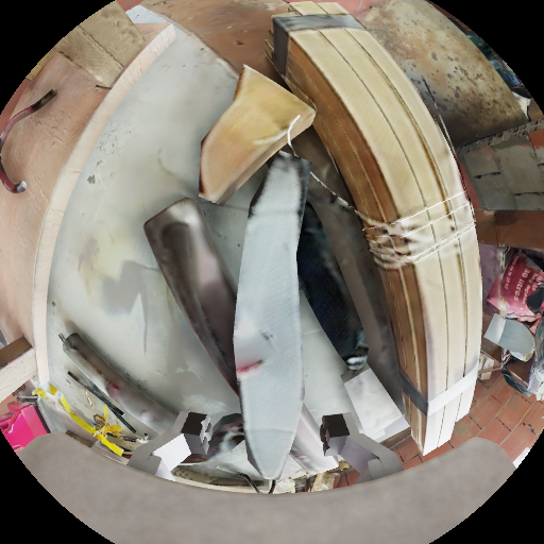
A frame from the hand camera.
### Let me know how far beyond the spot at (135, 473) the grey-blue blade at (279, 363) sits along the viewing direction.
0.064 metres

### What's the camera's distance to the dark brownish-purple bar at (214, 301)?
0.100 metres

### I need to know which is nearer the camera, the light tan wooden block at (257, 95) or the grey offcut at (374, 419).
the light tan wooden block

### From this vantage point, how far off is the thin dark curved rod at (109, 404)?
0.131 metres

